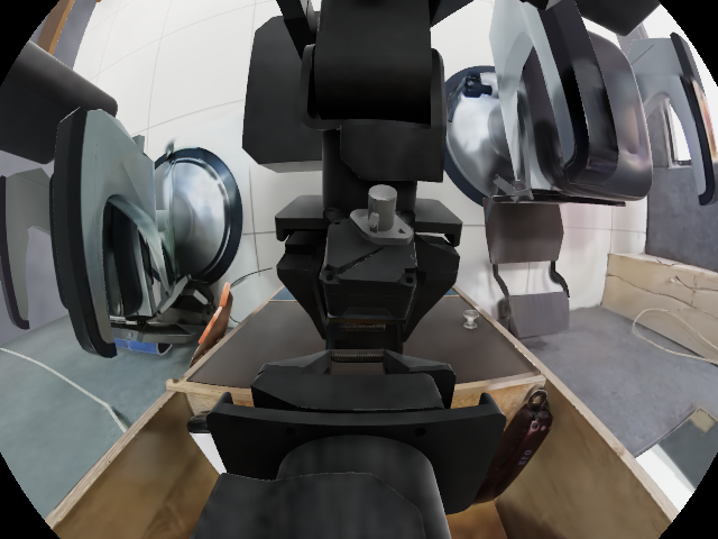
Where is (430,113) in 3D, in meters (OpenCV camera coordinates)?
(0.035, -0.077, 0.119)

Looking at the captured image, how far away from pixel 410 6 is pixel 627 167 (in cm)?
73.3

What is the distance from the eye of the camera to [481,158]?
947 millimetres

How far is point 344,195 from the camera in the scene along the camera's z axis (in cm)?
14.0

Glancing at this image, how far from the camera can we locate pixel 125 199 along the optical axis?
45.6cm

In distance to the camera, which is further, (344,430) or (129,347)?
(129,347)

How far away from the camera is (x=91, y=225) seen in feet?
1.134

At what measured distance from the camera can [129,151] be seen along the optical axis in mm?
441

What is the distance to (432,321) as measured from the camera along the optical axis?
0.394 meters

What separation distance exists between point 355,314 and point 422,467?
0.054m

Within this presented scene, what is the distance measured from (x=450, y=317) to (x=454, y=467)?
1.131 feet

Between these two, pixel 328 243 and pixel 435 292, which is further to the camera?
pixel 435 292

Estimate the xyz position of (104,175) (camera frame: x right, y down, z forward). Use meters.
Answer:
(-0.524, -0.193, 0.378)

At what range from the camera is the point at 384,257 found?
74mm

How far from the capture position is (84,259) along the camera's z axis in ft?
1.087

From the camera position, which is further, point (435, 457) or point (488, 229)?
point (488, 229)

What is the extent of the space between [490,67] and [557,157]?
2.694 feet
